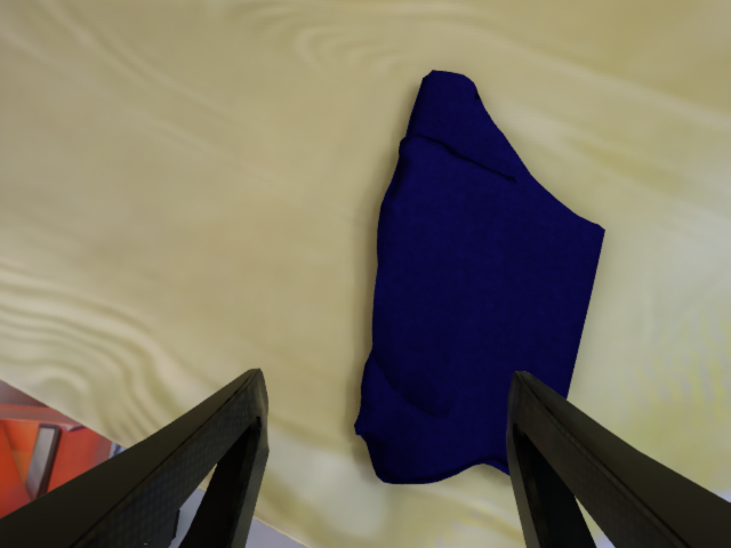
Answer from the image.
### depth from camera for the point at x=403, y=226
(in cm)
around 15.3 cm

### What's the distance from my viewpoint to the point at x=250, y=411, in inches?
around 3.4 in

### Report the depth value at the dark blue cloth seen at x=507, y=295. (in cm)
around 14.8 cm

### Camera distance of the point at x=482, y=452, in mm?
around 136 mm

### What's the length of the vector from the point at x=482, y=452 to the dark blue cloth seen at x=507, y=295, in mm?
around 59 mm

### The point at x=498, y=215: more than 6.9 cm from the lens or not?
yes

